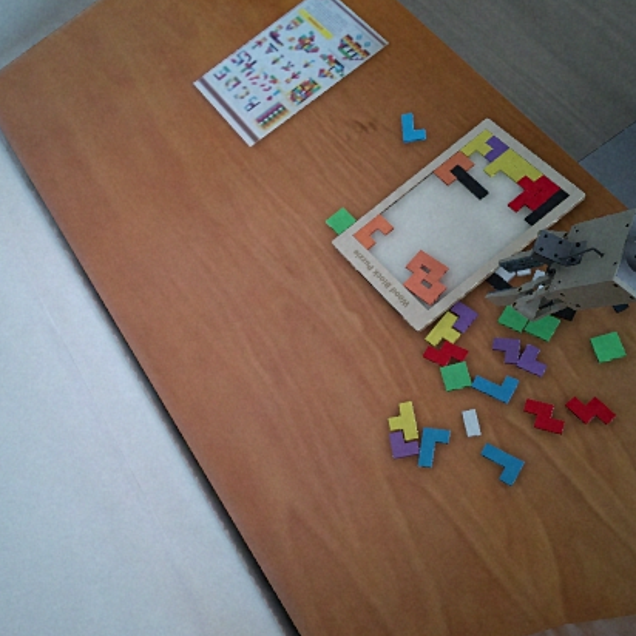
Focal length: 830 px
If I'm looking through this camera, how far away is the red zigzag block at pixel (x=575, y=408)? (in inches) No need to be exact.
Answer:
36
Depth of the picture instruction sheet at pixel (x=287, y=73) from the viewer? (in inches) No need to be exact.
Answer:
48
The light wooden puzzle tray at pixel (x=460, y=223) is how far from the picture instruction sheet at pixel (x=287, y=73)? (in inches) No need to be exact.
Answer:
15
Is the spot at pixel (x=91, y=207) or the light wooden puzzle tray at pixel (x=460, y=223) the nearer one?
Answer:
light wooden puzzle tray at pixel (x=460, y=223)
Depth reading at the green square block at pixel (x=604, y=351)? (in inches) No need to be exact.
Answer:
37
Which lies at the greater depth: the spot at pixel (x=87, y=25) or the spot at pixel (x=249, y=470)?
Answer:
spot at pixel (x=87, y=25)
